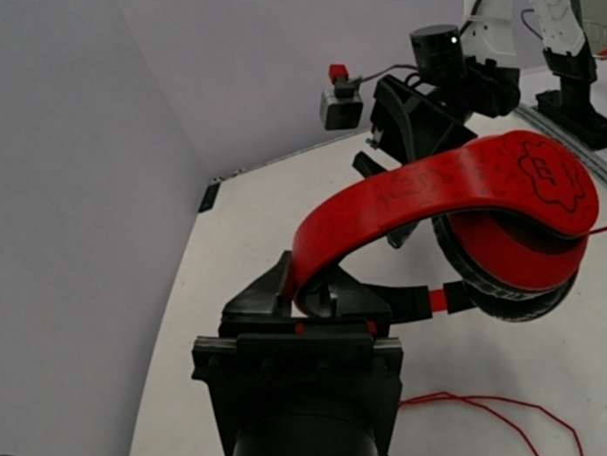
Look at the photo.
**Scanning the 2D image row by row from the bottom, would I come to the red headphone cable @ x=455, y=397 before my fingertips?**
yes

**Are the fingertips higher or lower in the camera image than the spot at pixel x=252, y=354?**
higher

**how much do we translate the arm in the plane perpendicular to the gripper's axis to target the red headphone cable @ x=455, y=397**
13.5 centimetres right and 13.5 centimetres down

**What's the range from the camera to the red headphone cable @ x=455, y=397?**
26.8 centimetres

